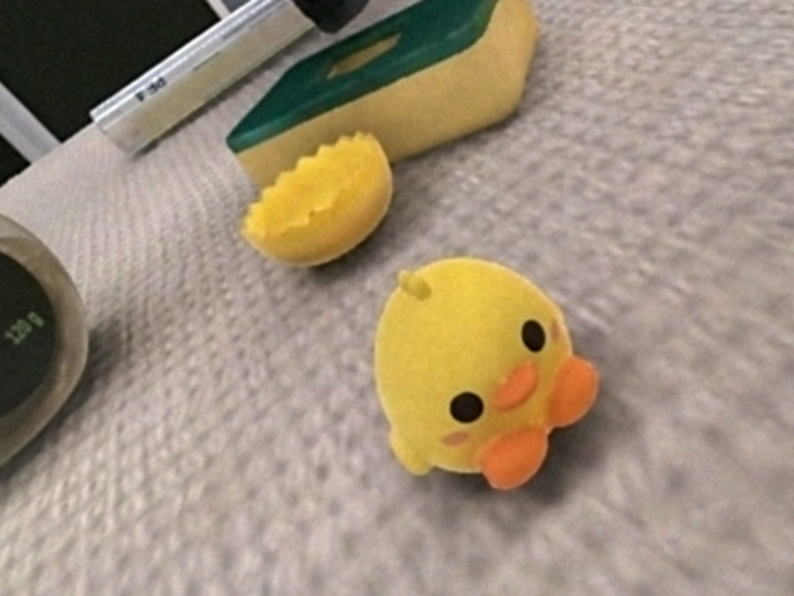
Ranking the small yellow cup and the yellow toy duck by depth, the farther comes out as the small yellow cup.
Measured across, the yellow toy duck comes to 35 millimeters.
